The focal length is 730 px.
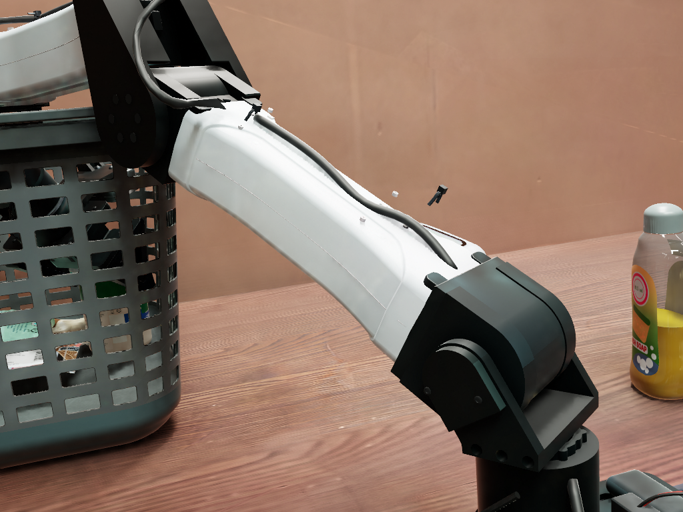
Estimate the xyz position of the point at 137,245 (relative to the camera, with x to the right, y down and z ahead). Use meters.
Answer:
(-0.156, -0.008, 0.558)

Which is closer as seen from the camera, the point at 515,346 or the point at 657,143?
the point at 515,346

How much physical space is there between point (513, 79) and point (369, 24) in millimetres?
263

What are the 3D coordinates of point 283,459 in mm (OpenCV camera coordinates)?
(-45, 160, 572)

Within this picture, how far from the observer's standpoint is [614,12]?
123.1 cm

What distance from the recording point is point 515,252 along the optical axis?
124.2cm

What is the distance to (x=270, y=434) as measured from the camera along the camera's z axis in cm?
61.9

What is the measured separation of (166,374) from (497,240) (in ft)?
2.50

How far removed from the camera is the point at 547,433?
0.35m

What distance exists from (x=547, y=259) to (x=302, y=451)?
2.314 ft

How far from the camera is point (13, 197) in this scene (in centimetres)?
51.9

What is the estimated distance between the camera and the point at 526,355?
0.34 m

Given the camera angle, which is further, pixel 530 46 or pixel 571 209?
pixel 571 209

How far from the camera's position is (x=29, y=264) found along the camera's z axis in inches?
21.01

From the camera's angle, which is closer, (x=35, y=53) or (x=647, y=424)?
(x=35, y=53)

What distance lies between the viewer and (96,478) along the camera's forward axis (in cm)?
56.6

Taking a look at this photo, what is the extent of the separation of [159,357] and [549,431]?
493 mm
